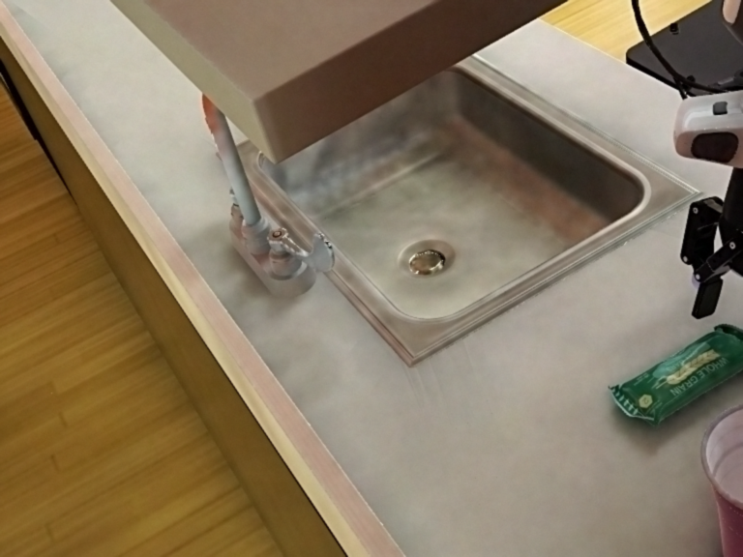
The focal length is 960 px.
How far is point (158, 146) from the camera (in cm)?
127.7
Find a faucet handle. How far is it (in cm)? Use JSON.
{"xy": [276, 241], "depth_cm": 96.9}
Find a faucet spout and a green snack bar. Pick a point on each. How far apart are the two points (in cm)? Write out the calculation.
Faucet spout: at (229, 162), depth ≈ 95.6 cm
Green snack bar: at (709, 353), depth ≈ 80.6 cm
Offset across the image ≈ 46.0 cm
Depth offset = 95.6 − 80.6 = 15.0 cm
Straight-line distance = √(offset across the image² + depth offset²) = √(46.0² + 15.0²) = 48.4 cm
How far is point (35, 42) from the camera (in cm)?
160.3
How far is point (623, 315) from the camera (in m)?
0.89
